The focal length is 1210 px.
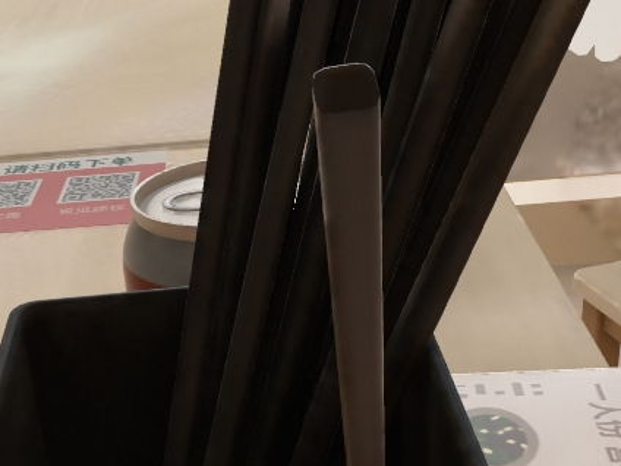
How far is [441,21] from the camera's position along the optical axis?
259 mm

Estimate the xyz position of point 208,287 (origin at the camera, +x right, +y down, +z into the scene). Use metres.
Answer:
(-0.021, 0.012, 0.255)

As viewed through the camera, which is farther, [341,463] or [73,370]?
[73,370]

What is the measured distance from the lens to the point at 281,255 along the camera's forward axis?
258 mm

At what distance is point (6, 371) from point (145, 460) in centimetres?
5.2

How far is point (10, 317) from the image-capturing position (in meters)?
0.254

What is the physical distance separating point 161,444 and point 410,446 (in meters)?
0.057

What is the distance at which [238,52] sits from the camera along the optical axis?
0.261 meters

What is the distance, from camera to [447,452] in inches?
8.57

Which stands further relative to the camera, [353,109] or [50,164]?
[50,164]

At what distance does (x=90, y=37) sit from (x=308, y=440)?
0.892m

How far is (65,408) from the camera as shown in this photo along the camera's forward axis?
0.882 feet

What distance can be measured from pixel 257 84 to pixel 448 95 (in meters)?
0.046

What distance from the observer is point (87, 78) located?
0.945m

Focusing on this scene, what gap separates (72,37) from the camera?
108.1cm

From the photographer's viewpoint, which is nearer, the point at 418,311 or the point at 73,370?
the point at 418,311

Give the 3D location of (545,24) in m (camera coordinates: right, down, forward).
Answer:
(0.042, -0.038, 0.223)
